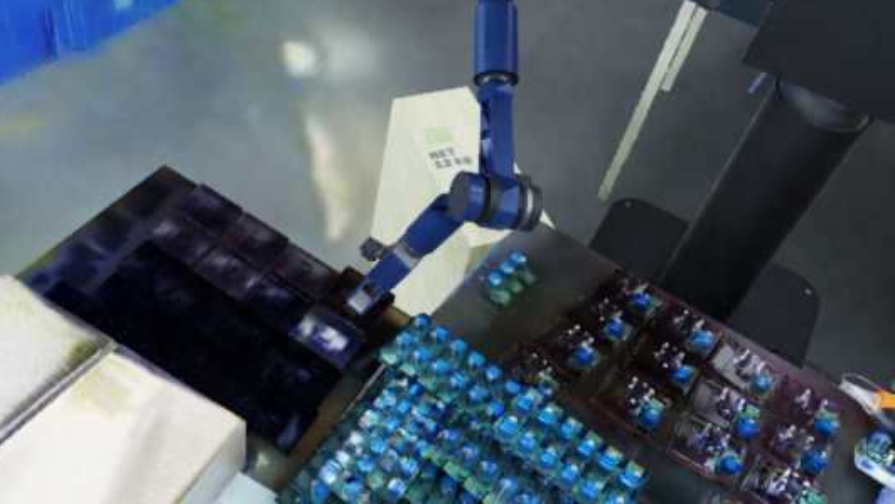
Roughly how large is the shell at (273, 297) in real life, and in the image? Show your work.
True size: about 9.1 cm
Edge pixels: (254, 284), (302, 316)
Size in pixels = sqrt((302 - 254)^2 + (316 - 284)^2) = 58 px
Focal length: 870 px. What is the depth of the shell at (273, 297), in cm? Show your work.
Depth = focal length * true size / size in pixels = 870 * 9.1 / 58 = 136.5 cm
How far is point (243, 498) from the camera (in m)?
1.115
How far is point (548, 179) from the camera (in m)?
2.605
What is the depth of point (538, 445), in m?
1.083
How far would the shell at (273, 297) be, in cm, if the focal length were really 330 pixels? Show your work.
Depth = focal length * true size / size in pixels = 330 * 9.1 / 58 = 51.8 cm
